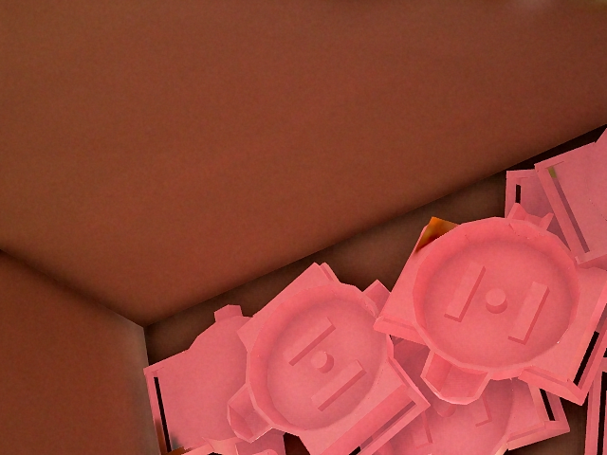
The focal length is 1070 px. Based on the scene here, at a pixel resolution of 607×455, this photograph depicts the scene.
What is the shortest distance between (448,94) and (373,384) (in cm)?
8.1

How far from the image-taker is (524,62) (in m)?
0.281

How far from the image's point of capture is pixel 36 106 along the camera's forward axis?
0.872ft

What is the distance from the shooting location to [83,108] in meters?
0.269

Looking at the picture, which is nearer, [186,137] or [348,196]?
[186,137]

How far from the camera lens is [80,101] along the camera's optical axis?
267 millimetres

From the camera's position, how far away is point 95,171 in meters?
0.291

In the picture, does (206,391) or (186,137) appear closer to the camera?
(186,137)

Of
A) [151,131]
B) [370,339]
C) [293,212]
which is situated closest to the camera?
[151,131]

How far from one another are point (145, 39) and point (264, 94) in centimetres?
3.7

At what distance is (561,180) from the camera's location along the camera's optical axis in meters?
0.286

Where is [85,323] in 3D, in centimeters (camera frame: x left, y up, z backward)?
(6.9, -3.0, -33.8)

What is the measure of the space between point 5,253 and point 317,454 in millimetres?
110

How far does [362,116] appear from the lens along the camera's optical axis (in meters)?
0.289

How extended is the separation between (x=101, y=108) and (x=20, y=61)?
26mm

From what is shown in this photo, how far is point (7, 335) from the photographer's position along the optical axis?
0.982 feet

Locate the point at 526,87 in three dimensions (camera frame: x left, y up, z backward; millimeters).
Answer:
(-61, 38, -290)

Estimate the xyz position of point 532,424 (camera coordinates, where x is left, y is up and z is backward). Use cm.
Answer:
(-5.9, -5.0, -27.4)

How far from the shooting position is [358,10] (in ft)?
0.838

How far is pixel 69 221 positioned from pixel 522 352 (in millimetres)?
133

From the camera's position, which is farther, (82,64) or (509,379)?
(509,379)

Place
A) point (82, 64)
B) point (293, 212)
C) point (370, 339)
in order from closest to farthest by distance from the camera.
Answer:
1. point (82, 64)
2. point (370, 339)
3. point (293, 212)
